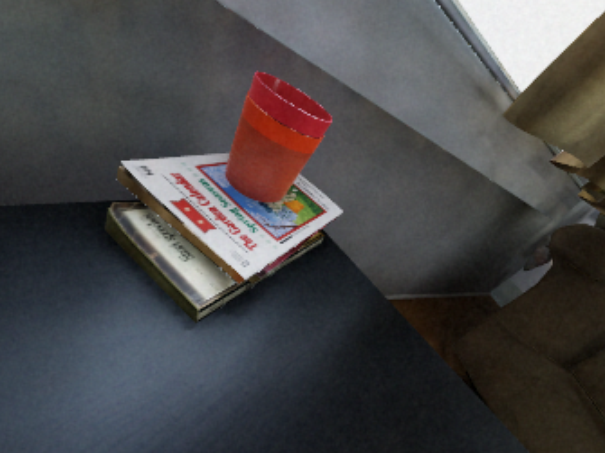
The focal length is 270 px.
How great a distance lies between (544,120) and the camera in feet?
1.189

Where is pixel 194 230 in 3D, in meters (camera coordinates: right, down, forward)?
(-0.072, 0.003, 0.216)

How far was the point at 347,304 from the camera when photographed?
0.287 meters

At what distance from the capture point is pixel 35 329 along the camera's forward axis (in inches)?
6.93

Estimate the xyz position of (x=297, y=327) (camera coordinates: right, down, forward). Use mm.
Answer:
(2, 90, 239)

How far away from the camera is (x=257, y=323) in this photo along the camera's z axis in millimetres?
228

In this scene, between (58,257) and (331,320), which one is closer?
(58,257)

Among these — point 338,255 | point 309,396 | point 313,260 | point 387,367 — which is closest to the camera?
point 309,396

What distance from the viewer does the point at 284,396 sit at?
0.193 meters

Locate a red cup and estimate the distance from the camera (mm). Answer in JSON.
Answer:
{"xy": [293, 112], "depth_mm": 222}

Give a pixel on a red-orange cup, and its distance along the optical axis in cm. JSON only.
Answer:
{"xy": [255, 170], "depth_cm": 25.8}

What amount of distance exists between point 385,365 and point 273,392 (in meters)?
0.115

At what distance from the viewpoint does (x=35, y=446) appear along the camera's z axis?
14.3cm

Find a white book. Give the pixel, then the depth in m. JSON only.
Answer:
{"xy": [237, 230], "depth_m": 0.239}

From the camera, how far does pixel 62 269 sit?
20.6 cm

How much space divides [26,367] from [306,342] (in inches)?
6.21

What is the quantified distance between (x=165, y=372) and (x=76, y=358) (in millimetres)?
43

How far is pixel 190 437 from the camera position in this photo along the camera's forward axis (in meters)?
0.160

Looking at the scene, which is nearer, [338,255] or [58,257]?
[58,257]

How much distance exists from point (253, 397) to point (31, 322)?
0.421 ft
